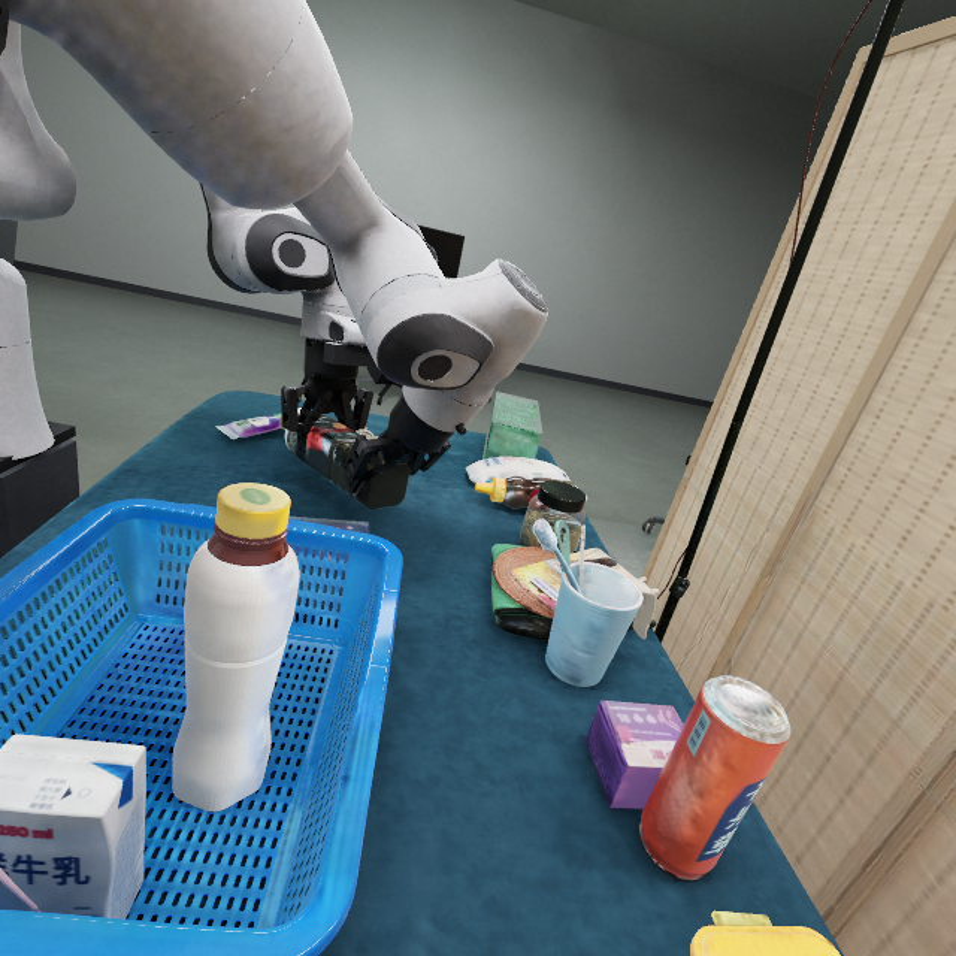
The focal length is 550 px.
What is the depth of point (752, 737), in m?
0.341
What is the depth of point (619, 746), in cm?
43.4
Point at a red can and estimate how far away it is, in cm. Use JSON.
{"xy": [681, 814], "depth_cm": 37.8}
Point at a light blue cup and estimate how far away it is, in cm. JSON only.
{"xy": [572, 649], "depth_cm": 53.7}
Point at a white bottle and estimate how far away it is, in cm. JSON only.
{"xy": [229, 646], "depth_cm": 31.8}
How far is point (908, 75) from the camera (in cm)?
114.2
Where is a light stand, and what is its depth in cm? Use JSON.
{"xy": [705, 511], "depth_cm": 104.4}
